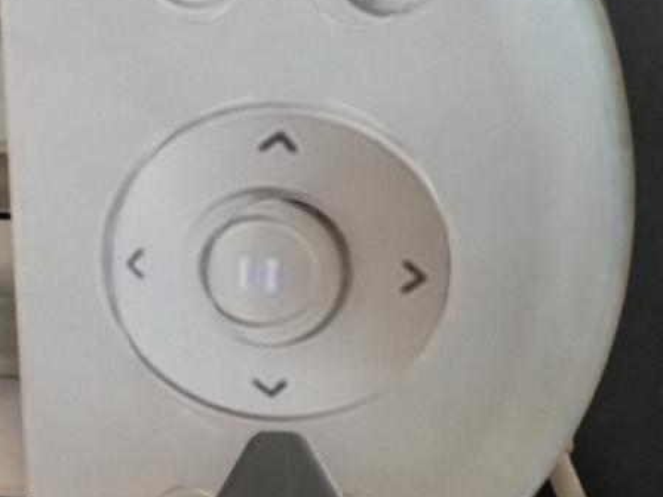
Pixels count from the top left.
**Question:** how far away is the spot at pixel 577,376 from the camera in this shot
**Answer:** 15.6 cm.

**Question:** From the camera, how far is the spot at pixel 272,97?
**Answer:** 13.8 cm.

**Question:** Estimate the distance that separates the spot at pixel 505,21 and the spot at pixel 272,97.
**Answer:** 2.5 cm.

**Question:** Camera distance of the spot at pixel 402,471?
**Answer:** 16.1 cm.

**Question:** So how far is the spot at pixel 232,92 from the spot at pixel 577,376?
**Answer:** 5.3 cm.

